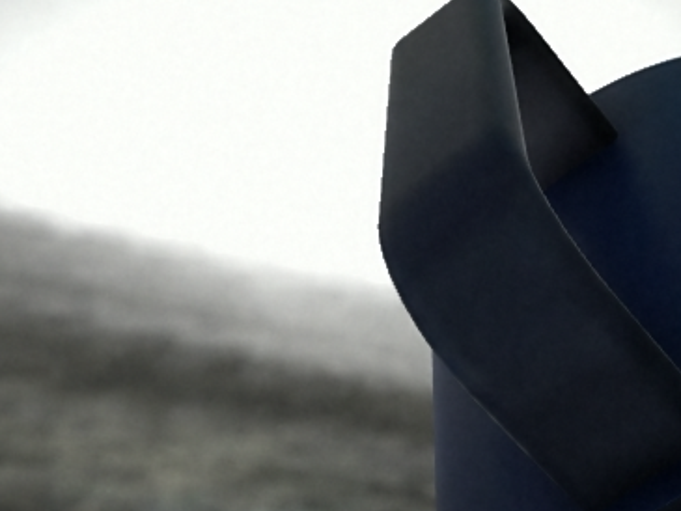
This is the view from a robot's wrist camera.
> Give me the range from the camera to the spot at (262, 127). Roughly is fine. Tell me briefly.
34 cm from the camera.
> Guess how far the spot at (183, 472) is from the lens. Roughly is fine. Tell me briefly.
About 37 cm.
> i need the depth for the spot at (202, 454)
Roughly is fine. Tell me briefly.
Around 37 cm.
> Which lies at a shorter distance from the camera: the spot at (454, 58) or the spot at (237, 12)? Tell me briefly.
The spot at (454, 58) is in front.
> Estimate how far from the lens the spot at (0, 433) is. Roughly is fine. Tell me briefly.
It's 37 cm away.
